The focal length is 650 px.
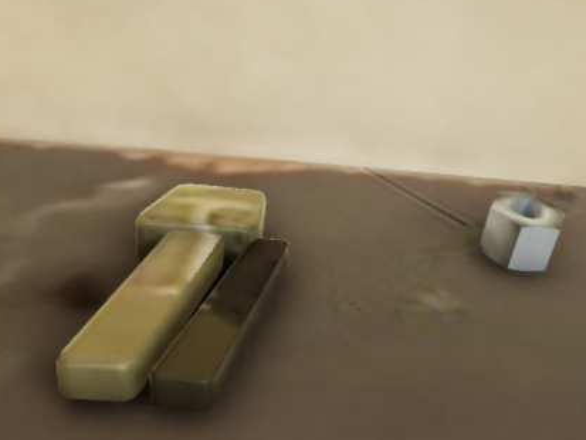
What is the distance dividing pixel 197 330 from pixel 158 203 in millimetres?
43

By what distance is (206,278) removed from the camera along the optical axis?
0.153m

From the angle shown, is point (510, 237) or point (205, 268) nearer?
point (205, 268)

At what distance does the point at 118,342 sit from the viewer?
0.124m

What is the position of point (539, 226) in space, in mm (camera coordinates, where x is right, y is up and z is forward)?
(67, -2, 173)

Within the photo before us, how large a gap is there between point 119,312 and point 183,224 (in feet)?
0.109

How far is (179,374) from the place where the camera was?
0.400 ft

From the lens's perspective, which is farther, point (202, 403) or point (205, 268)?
point (205, 268)

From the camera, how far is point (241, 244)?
0.162 metres

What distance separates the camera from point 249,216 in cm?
16.3

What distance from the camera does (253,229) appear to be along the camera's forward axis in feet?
0.528

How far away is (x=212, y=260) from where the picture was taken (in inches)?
6.08

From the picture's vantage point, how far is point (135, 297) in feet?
0.447

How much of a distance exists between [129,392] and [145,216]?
0.157 ft

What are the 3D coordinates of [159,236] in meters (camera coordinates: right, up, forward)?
(-0.032, -0.004, 0.160)

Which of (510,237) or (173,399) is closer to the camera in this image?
(173,399)

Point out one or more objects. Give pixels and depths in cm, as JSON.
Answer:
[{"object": "loose silver nut", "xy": [520, 222], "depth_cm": 17.4}]
